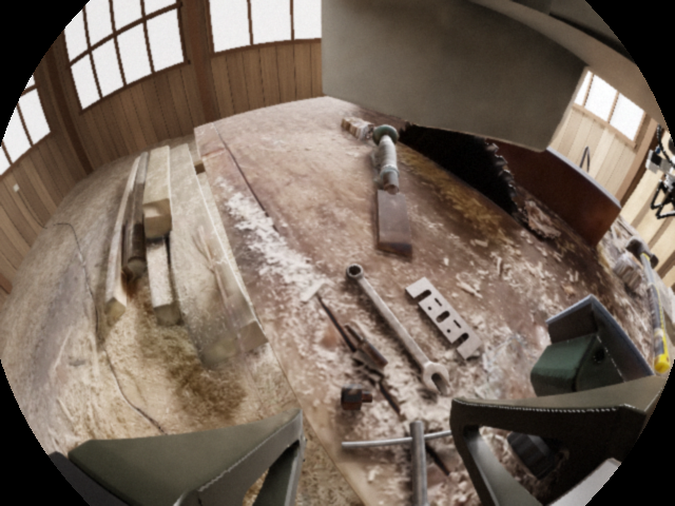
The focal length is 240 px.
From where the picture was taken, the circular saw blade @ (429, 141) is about 371 millimeters away.
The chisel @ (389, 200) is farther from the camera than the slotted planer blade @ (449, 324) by 96 millimeters.
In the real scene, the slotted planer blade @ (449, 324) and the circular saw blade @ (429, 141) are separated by 321 millimeters, point to point.
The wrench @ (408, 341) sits 175 millimeters from the camera.
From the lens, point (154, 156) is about 1292 millimeters away.
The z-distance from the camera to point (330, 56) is 19 millimeters.
